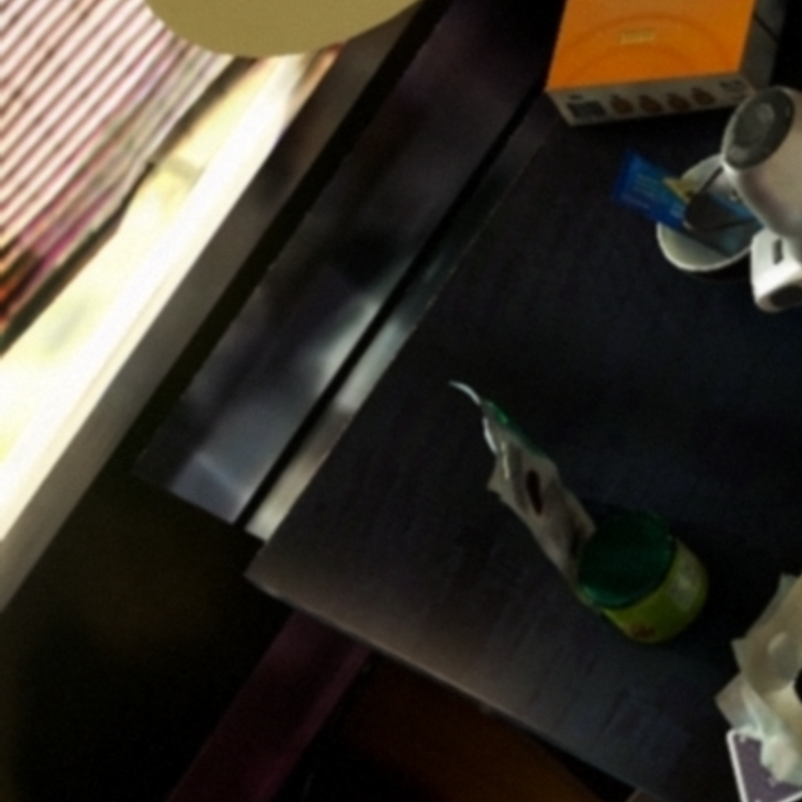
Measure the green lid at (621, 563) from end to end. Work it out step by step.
Actual span ≈ 8.8 cm
Opposite edges: (586, 599), (664, 521)
Span in pixels = √((664 − 586)² + (599 − 521)²) = 110 px
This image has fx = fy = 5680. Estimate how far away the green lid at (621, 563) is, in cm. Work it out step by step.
Distance from the camera = focal length × actual span ÷ span in pixels = 5680 × 8.8 ÷ 110 = 454.4 cm
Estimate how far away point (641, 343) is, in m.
4.734
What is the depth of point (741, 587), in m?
4.545
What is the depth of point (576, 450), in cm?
470.7
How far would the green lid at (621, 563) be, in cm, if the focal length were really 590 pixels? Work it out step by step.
Distance from the camera = focal length × actual span ÷ span in pixels = 590 × 8.8 ÷ 110 = 47.2 cm
